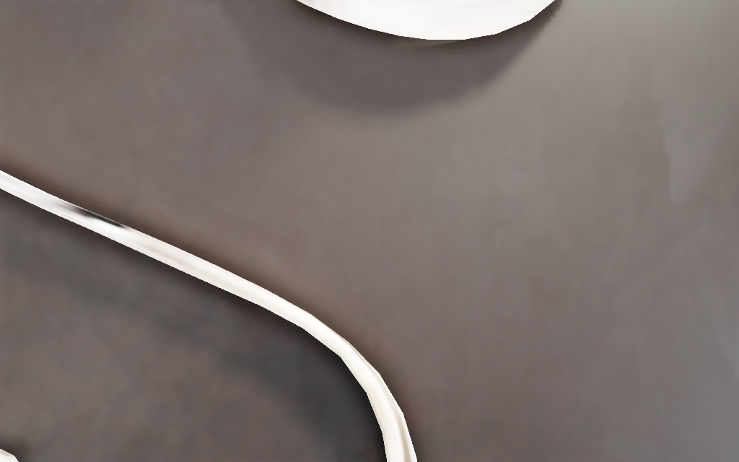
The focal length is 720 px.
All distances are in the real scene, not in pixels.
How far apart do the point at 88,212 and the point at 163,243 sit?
12 millimetres

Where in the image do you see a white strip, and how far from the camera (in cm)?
[395,451], 10.5 cm

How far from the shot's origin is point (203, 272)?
0.106 meters

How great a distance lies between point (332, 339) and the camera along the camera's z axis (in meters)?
0.106

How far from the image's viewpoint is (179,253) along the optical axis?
0.106 meters

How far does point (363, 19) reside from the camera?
0.109 meters

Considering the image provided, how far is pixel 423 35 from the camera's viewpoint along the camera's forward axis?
0.111 meters

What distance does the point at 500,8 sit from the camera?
0.346ft

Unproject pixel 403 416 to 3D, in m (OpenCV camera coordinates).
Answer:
(0.005, 0.029, 0.113)

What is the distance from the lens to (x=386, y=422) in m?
0.105

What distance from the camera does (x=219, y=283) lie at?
10.7 cm

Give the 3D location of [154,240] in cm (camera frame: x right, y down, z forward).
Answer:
(-3.2, 0.1, 10.6)

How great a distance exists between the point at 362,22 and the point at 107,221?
4.9 cm
